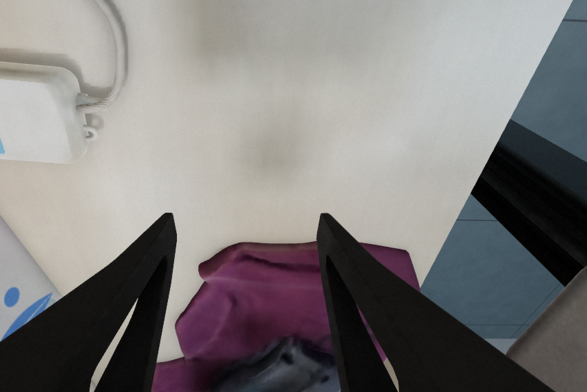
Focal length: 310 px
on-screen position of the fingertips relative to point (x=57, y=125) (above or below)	below
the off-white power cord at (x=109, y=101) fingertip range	0.160 m
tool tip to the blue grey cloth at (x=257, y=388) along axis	0.085 m
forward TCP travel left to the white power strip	0.111 m
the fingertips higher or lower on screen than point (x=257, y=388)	higher
